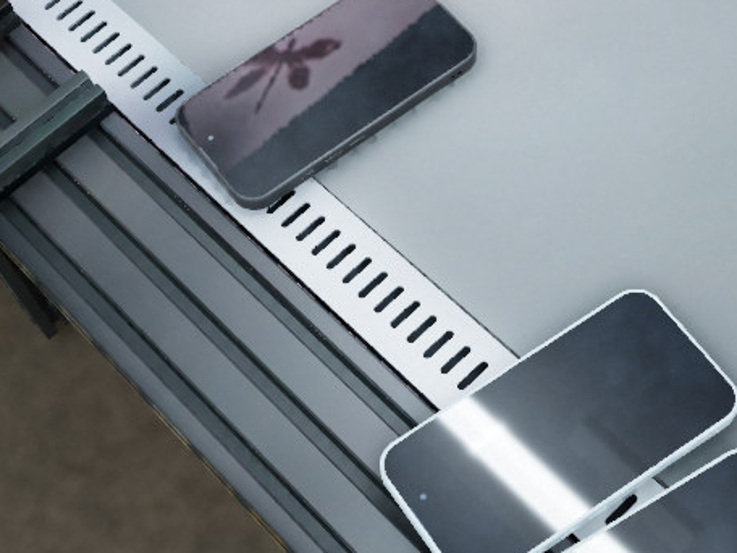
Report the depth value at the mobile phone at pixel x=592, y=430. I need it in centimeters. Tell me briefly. 58.0 cm from the camera.
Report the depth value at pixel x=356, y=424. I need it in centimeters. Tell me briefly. 60.2 cm from the camera.
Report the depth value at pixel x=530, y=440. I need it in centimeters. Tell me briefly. 58.0 cm from the camera.
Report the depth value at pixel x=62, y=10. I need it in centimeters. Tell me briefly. 72.6 cm from the camera.
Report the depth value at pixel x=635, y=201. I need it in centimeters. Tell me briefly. 64.1 cm from the camera.
